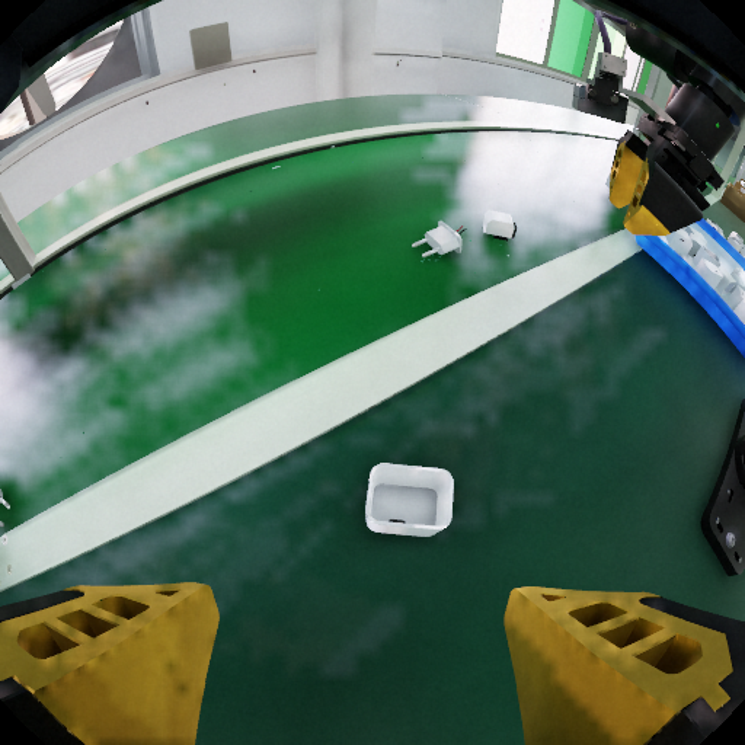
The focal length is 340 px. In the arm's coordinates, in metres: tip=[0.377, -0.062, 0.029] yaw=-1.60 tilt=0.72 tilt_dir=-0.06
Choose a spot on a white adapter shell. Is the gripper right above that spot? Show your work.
White adapter shell: pixel (427, 498)
Where the gripper would land: (361, 593)
Offset right in the image ≈ 0.035 m
Offset up in the image ≈ 0.051 m
Image right, in the arm's axes = (cos(yaw), sin(yaw)) = (cos(-1.60), sin(-1.60)) = (-0.029, -1.000)
Image up, in the arm's axes = (-sin(yaw), cos(yaw)) = (1.000, -0.029)
Move = offset right * image right + offset up * image up = 0.035 * (-0.029, -1.000) + 0.051 * (1.000, -0.029) = (0.050, -0.036) m
New position = tip + move = (0.377, -0.062) + (0.050, -0.036) = (0.427, -0.098) m
Length of the move = sqrt(0.050^2 + (-0.036)^2) = 0.062 m
Lined up (within 0.02 m)? 0.062 >= 0.02, so no
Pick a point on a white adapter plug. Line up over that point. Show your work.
White adapter plug: pixel (445, 243)
Where the gripper would land: (361, 593)
Offset right in the image ≈ 0.072 m
Offset up in the image ≈ 0.272 m
Image right, in the arm's axes = (cos(yaw), sin(yaw)) = (cos(-1.60), sin(-1.60)) = (-0.029, -1.000)
Image up, in the arm's axes = (-sin(yaw), cos(yaw)) = (1.000, -0.029)
Move = offset right * image right + offset up * image up = 0.072 * (-0.029, -1.000) + 0.272 * (1.000, -0.029) = (0.270, -0.080) m
New position = tip + move = (0.377, -0.062) + (0.270, -0.080) = (0.647, -0.142) m
Length of the move = sqrt(0.270^2 + (-0.080)^2) = 0.282 m
Already lined up (within 0.02 m)? 0.282 >= 0.02, so no
